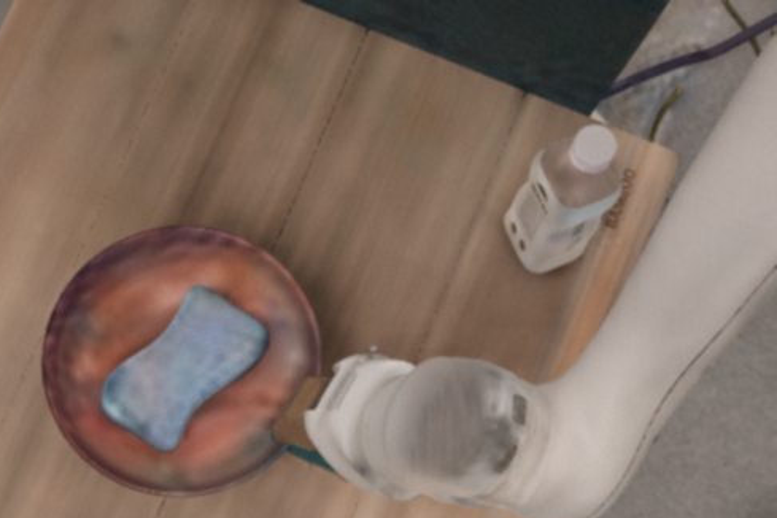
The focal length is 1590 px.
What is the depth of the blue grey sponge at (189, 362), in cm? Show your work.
Real span ≈ 12.6 cm
Edges: (125, 430), (240, 308)
Span in pixels = sqrt((240 - 125)^2 + (430 - 308)^2) = 168 px
Distance from the camera = focal length * real span / span in pixels = 1590 * 12.6 / 168 = 119.2 cm
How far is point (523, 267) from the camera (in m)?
1.353
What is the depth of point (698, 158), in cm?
85.2
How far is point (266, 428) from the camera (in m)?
1.197
